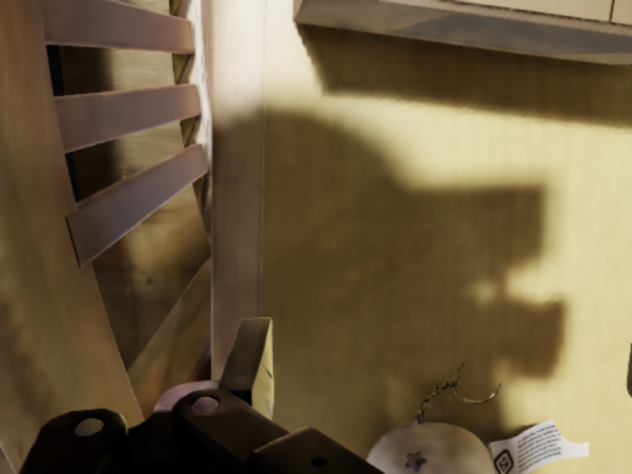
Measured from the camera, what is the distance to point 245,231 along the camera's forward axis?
31.7 centimetres

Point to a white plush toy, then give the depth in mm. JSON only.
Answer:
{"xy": [444, 458], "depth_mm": 309}

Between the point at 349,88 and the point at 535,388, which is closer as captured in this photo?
the point at 349,88

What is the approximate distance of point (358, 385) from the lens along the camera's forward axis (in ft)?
1.130

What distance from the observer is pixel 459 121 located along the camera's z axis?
0.310 m

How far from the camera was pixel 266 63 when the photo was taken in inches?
11.66

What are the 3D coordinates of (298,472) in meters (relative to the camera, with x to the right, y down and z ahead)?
(-0.002, 0.032, 0.087)

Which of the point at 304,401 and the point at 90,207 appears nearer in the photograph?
the point at 90,207

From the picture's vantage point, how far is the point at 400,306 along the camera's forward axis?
33.4 cm

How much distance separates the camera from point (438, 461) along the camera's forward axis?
308 mm

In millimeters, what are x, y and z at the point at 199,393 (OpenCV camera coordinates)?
(-21, 28, 115)

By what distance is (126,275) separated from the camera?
3.684ft

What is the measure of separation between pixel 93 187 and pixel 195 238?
18.9 centimetres

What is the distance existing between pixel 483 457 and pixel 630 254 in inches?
5.10

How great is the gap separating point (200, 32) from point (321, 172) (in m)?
0.240

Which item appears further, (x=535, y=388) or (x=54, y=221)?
(x=535, y=388)

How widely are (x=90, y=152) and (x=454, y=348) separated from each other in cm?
86.8

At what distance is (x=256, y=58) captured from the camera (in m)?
0.295
